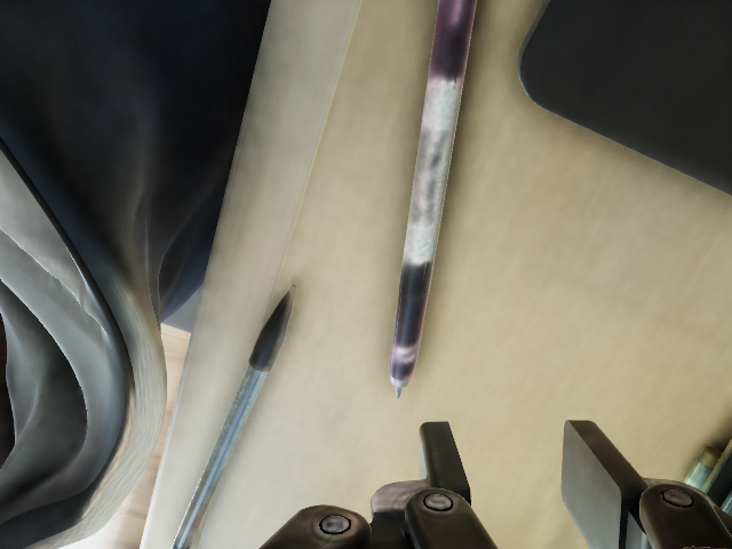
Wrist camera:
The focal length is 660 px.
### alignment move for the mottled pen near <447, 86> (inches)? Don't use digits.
zero inches to the left; four inches up

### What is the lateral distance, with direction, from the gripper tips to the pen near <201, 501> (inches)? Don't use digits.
four inches to the left

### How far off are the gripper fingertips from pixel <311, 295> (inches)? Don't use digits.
four inches

